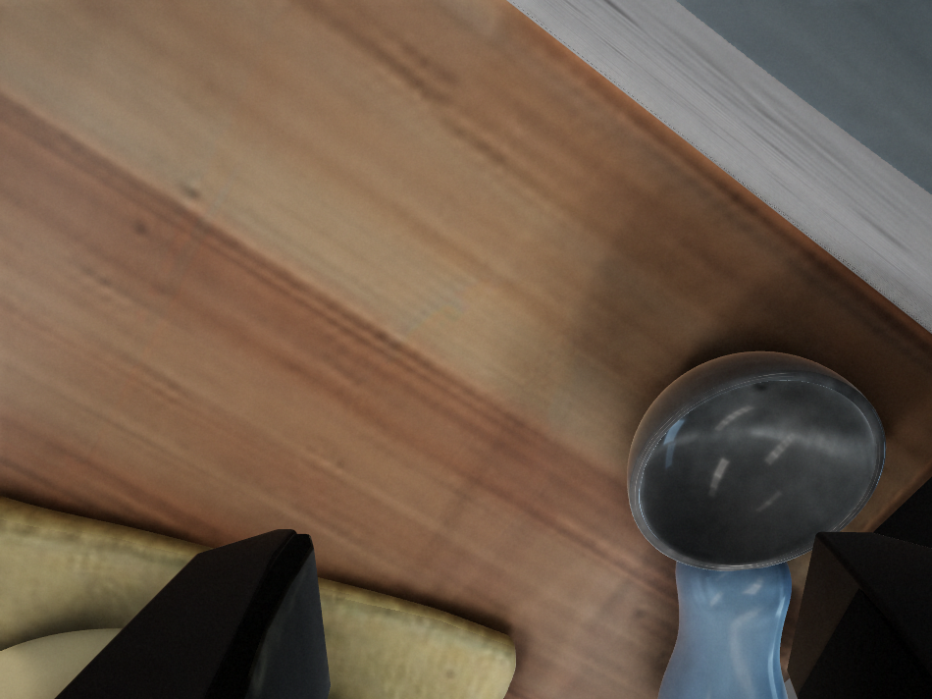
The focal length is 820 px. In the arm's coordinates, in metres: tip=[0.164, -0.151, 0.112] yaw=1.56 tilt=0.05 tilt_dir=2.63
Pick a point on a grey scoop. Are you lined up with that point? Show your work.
Grey scoop: at (712, 497)
Where the gripper would land: (536, 416)
Offset right in the image ~ 0.028 m
Offset up in the image ~ -0.013 m
Image right, in the arm's axes = (cos(yaw), sin(yaw)) = (cos(1.56), sin(1.56)) = (0.011, 1.000)
Image up, in the arm's axes = (-sin(yaw), cos(yaw)) = (-1.000, 0.011)
Move = offset right * image right + offset up * image up = 0.028 * (0.011, 1.000) + (-0.013) * (-1.000, 0.011) = (0.013, 0.028) m
Goal = tip + move = (0.164, -0.151) + (0.013, 0.028) = (0.177, -0.123) m
Length of the move = sqrt(0.013**2 + 0.028**2) = 0.031 m
Lined up (within 0.02 m)? 0.031 >= 0.02, so no
